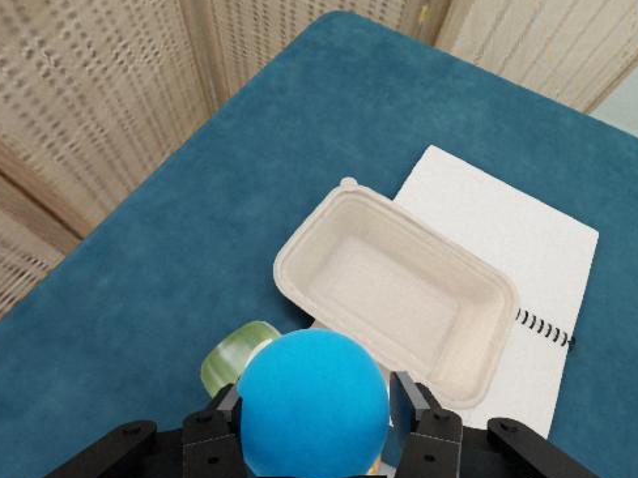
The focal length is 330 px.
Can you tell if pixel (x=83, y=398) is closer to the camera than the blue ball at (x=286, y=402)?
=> No
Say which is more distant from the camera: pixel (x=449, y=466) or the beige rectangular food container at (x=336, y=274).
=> The beige rectangular food container at (x=336, y=274)
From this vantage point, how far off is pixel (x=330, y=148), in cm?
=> 39.4 centimeters
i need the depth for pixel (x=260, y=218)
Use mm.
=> 341 millimeters
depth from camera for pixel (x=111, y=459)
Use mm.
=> 81 millimeters
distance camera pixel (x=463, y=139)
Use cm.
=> 42.0 centimeters
